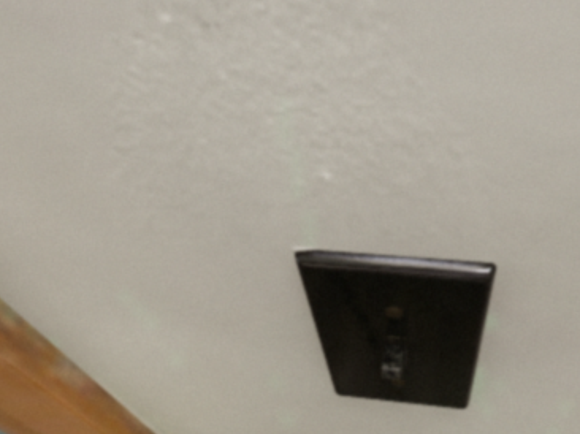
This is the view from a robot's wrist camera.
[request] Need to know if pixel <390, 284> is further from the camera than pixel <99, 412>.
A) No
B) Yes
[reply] A
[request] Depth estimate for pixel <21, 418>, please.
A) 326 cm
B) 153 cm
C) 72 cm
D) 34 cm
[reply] D
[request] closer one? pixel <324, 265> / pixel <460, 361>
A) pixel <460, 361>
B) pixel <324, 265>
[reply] B
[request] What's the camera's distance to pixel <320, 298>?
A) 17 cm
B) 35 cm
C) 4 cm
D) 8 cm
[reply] A
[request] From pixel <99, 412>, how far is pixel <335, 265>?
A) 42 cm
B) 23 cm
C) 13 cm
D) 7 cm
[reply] B
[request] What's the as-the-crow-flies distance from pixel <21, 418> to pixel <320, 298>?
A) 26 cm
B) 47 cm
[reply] A
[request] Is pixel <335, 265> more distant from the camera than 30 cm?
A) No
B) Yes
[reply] A
